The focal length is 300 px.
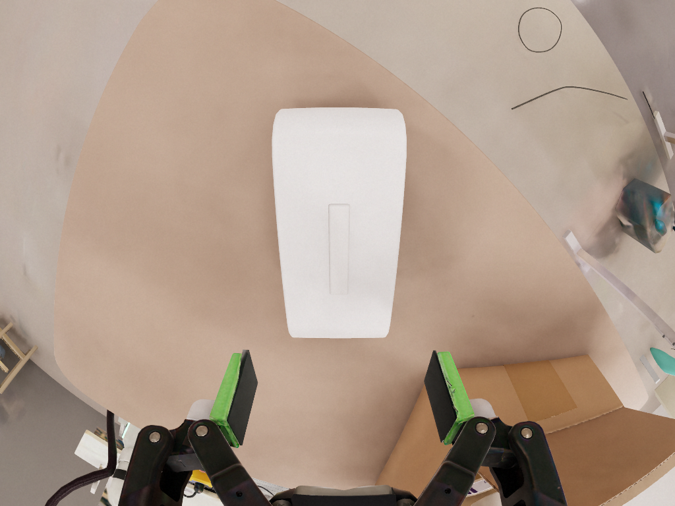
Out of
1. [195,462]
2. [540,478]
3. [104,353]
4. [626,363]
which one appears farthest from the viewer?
[626,363]

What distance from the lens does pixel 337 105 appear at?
179 mm

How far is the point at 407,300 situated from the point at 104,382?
17.19 inches

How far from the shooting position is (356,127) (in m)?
0.125

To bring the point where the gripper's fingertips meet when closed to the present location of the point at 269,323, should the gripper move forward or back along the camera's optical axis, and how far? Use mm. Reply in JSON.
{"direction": "forward", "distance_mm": 115}

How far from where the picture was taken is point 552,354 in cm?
29.0

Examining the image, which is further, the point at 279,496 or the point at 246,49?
the point at 246,49

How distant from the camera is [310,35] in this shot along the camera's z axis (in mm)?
157

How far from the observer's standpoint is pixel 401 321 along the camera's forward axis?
0.848 feet

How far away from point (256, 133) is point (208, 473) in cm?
18.9

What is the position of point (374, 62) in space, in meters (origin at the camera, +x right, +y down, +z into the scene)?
(0.023, -0.121, 0.166)

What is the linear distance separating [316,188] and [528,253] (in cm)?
20.1

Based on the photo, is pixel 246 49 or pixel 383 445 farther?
pixel 383 445

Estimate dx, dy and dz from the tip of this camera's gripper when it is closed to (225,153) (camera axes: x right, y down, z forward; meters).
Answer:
(-0.080, -0.118, 0.048)

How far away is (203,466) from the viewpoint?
0.076m

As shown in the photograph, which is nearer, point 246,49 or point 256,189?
point 246,49

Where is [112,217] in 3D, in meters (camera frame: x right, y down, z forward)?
(-0.196, -0.031, 0.212)

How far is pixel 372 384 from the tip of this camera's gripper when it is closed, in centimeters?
18.2

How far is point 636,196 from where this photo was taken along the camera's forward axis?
3.138ft

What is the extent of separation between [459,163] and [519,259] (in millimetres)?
105

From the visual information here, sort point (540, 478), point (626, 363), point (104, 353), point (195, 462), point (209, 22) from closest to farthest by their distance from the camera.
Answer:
point (540, 478)
point (195, 462)
point (209, 22)
point (104, 353)
point (626, 363)

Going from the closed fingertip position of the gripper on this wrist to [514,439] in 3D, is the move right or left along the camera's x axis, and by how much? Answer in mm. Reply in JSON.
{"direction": "right", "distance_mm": 61}

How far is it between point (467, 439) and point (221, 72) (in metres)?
0.236

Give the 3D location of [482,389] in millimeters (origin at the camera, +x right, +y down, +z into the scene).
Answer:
(146, 138, 261)

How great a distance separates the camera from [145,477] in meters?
0.066

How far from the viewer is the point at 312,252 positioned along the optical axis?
148 mm

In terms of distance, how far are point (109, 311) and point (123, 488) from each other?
10.56 inches
